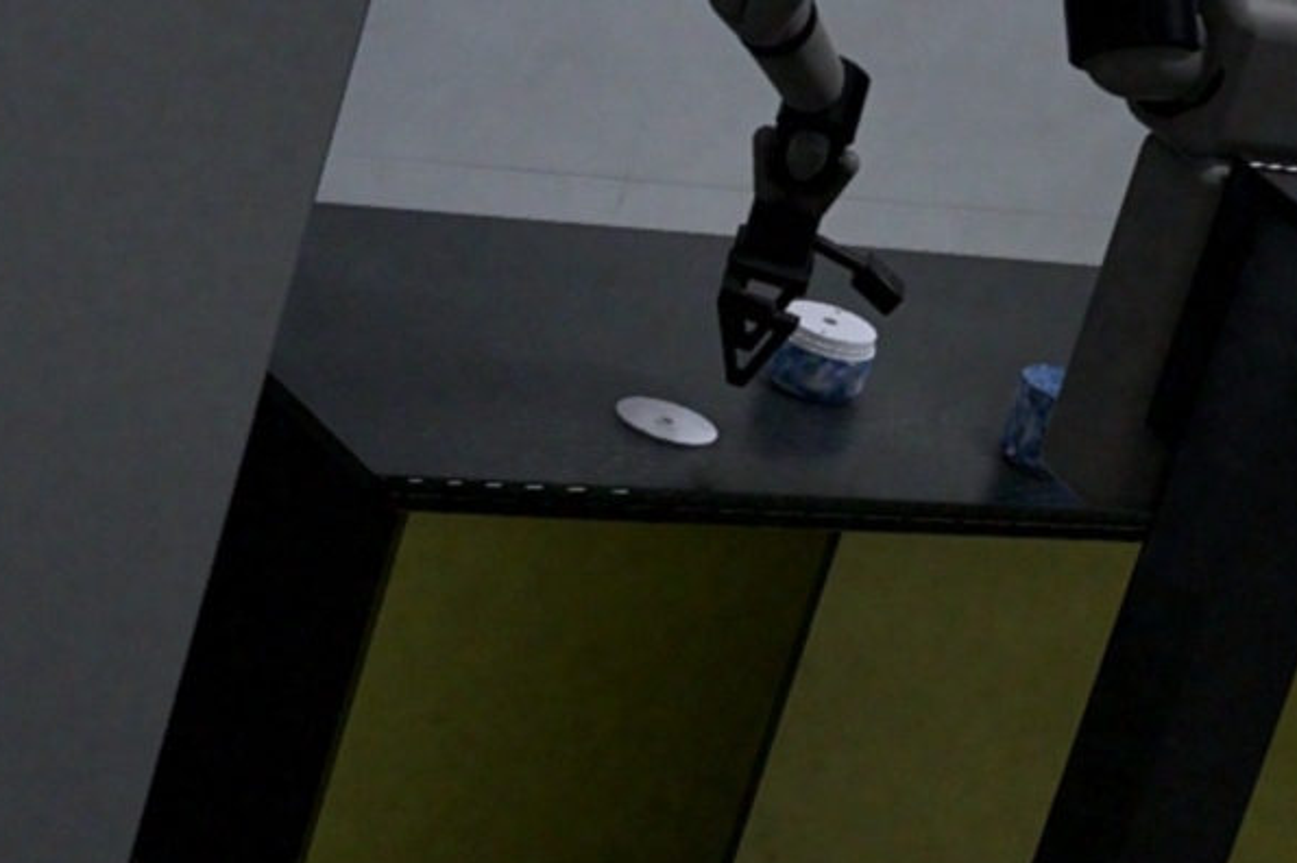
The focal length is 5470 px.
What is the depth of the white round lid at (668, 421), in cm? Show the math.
True size ~ 8.4 cm
Opposite edges: (616, 408), (716, 433)
Size in pixels = sqrt((716 - 616)**2 + (433 - 408)**2) = 103 px
Depth = focal length * true size / size in pixels = 5470 * 8.4 / 103 = 446.1 cm
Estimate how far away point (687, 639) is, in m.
4.43
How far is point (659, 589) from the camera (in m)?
4.39
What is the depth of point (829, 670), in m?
4.53
